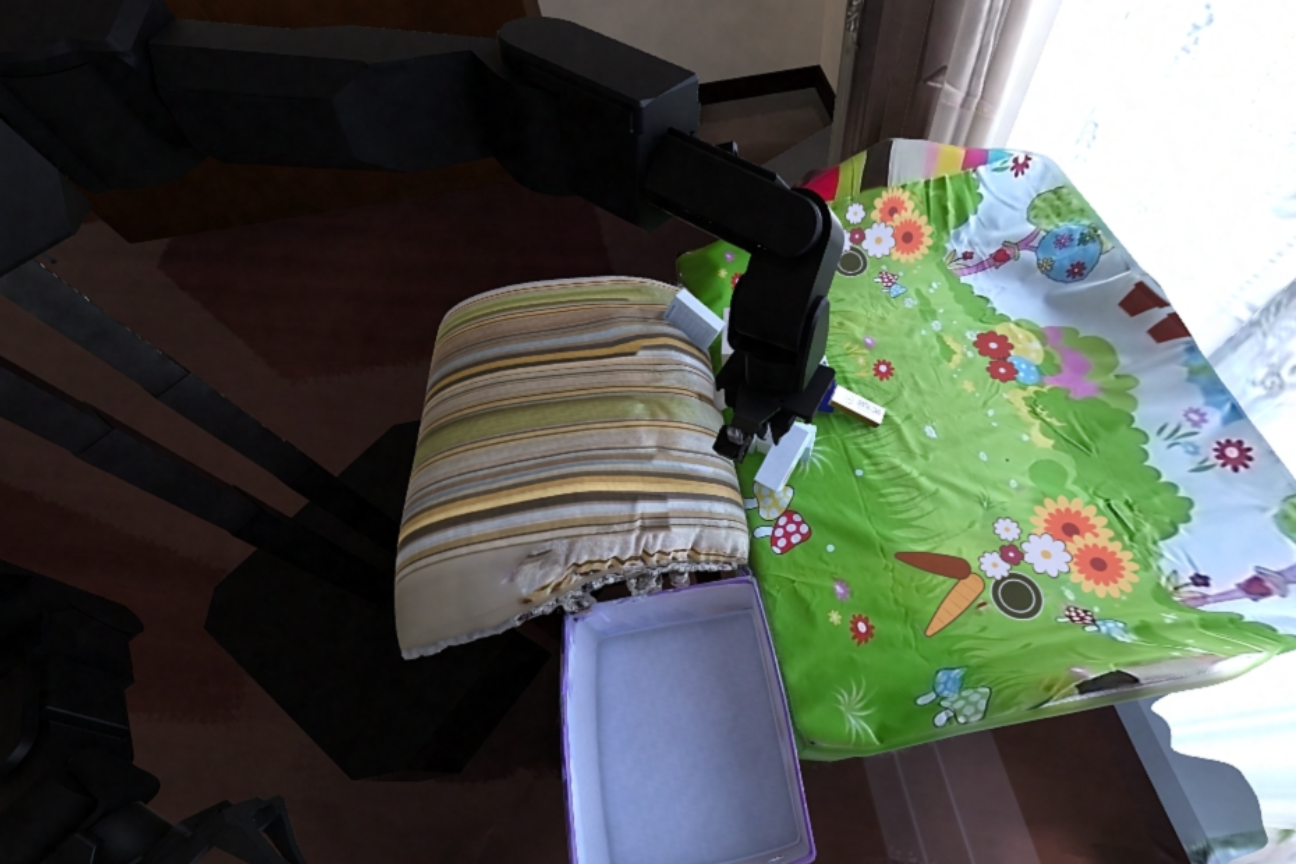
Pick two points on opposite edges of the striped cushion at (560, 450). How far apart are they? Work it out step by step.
True size ≈ 41.9 cm
Opposite edges: (408, 484), (721, 414)
Size in the image = sqrt((721 - 408)^2 + (484 - 414)^2) = 321 px
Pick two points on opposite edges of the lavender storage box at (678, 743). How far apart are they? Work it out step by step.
True size ≈ 26.4 cm
Opposite edges: (561, 765), (791, 722)
Size in the image = sqrt((791 - 561)^2 + (765 - 722)^2) = 234 px
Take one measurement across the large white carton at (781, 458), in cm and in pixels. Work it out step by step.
True size ≈ 8.5 cm
Opposite edges: (767, 486), (799, 426)
Size in the image = sqrt((799 - 767)^2 + (486 - 426)^2) = 68 px
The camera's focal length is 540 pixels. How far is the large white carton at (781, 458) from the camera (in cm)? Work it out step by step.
Depth = focal length * true size / size in the image = 540 * 8.5 / 68 = 67.5 cm
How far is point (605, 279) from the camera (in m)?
0.886
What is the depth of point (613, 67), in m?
0.421
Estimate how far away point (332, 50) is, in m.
0.428
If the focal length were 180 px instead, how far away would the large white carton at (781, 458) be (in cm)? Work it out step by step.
Depth = focal length * true size / size in the image = 180 * 8.5 / 68 = 22.5 cm
